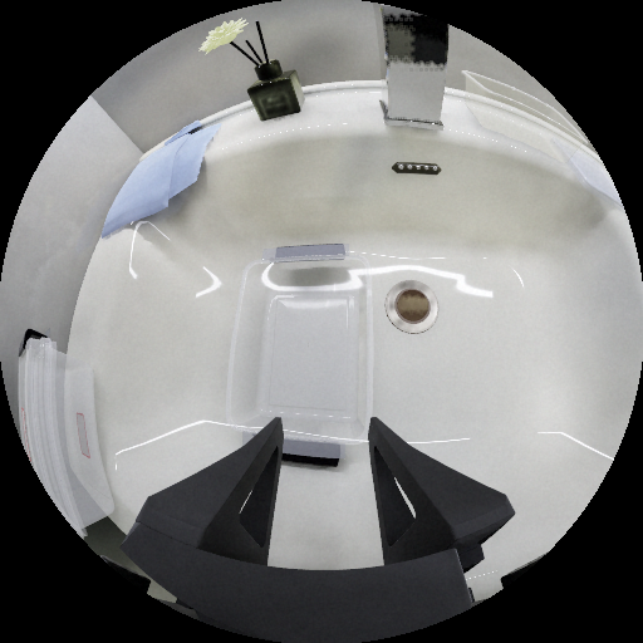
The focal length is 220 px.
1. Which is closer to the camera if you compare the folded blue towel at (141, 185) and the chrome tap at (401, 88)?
chrome tap
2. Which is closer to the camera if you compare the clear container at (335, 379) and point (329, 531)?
point (329, 531)
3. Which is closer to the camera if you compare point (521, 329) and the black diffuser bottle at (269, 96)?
black diffuser bottle at (269, 96)
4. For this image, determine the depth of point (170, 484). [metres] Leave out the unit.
0.127
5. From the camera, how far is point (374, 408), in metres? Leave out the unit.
0.201
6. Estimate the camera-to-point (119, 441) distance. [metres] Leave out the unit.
0.129
